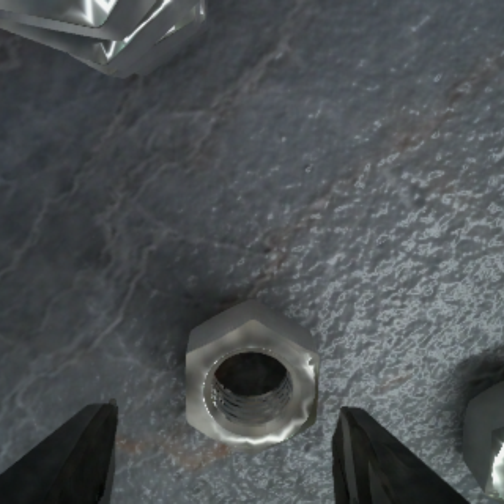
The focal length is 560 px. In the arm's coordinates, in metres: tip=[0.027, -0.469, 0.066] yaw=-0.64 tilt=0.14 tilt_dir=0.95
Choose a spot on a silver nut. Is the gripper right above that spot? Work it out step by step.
Silver nut: pixel (218, 344)
Spot straight below the gripper: (229, 386)
Offset right in the picture ≈ -0.003 m
Offset up in the picture ≈ 0.015 m
Picture right, in the arm's axes = (cos(yaw), sin(yaw)) = (cos(-0.64), sin(-0.64)) = (0.802, -0.597)
Picture up, in the arm's axes = (-sin(yaw), cos(yaw)) = (0.597, 0.802)
Move = offset right * picture right + offset up * picture up = -0.003 * (0.802, -0.597) + 0.015 * (0.597, 0.802) = (0.007, 0.014) m
New position = tip + move = (0.027, -0.469) + (0.007, 0.014) = (0.034, -0.455) m
Length of the move = sqrt(0.007^2 + 0.014^2) = 0.016 m
Lined up (within 0.02 m)? 0.016 < 0.02, so yes
